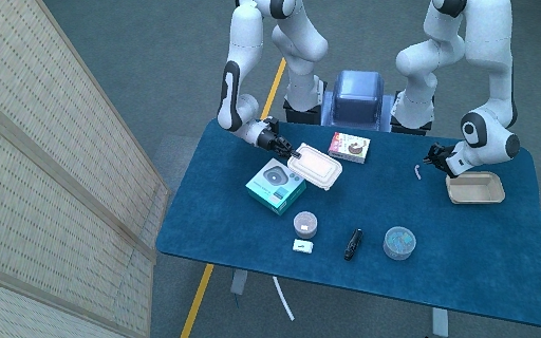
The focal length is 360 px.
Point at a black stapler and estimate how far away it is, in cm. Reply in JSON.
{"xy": [356, 240], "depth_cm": 127.0}
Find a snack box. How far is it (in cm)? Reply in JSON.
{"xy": [359, 150], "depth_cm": 149.5}
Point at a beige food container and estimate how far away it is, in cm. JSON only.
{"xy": [464, 186], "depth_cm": 139.3}
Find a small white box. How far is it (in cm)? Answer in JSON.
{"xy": [300, 247], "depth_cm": 131.7}
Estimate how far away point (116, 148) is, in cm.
177.4
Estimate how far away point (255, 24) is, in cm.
113.6
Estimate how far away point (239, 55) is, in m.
1.183
